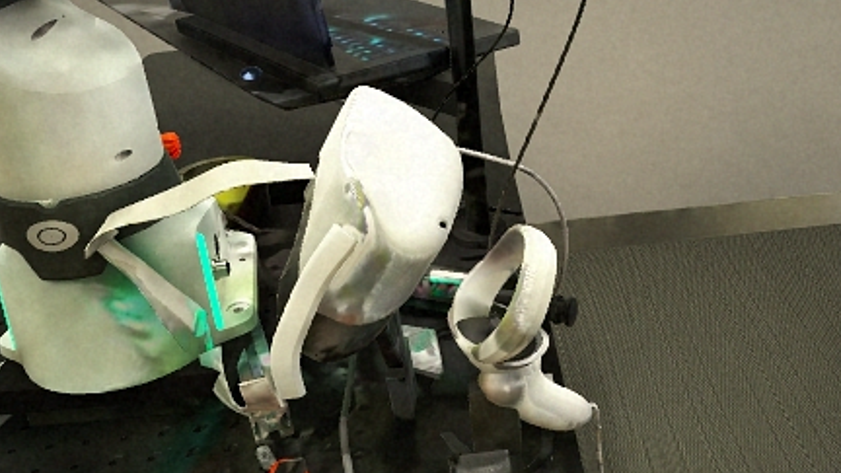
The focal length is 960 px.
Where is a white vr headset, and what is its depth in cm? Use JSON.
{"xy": [392, 240], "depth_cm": 55.5}
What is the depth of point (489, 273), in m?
0.649
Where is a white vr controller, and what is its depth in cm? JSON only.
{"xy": [507, 329], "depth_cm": 57.3}
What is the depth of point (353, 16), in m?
1.017
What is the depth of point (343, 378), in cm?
74.7
